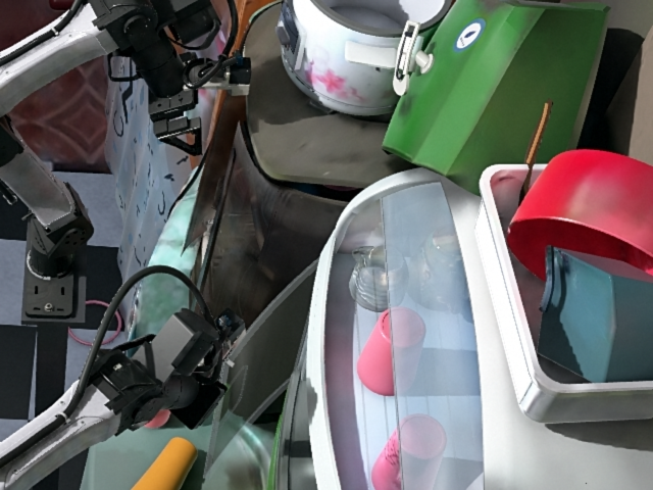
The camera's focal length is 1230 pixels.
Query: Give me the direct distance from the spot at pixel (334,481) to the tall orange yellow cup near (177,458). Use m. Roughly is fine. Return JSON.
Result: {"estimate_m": 0.6}
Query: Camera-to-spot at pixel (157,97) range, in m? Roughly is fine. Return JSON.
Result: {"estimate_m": 1.7}
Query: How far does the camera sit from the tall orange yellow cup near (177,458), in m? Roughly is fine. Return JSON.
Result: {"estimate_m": 2.0}
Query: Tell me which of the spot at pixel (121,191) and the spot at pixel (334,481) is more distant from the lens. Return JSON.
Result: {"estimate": "spot at pixel (121,191)"}
